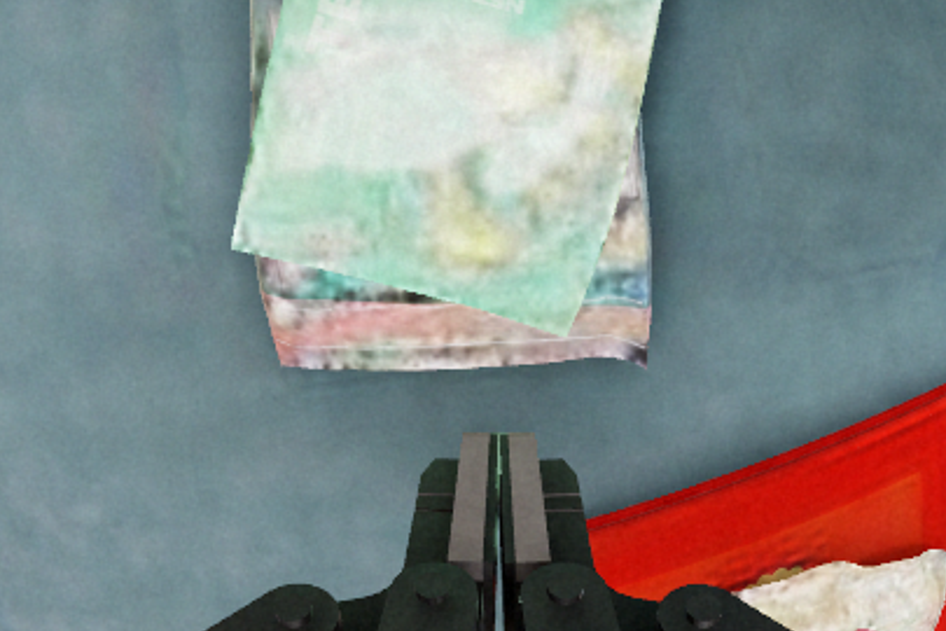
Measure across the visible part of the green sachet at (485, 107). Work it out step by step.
Physical size ≈ 9.0 cm
Edge pixels: (270, 58), (632, 142)
Size in the image = √((632 − 270)² + (142 − 58)²) = 372 px
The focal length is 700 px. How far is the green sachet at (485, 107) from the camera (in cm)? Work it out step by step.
Distance = focal length × physical size / size in the image = 700 × 9.0 / 372 = 16.9 cm
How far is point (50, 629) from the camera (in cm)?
20.9
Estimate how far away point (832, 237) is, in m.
0.188
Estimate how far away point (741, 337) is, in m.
0.192
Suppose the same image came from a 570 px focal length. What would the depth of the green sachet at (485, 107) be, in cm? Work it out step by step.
Distance = focal length × physical size / size in the image = 570 × 9.0 / 372 = 13.8 cm
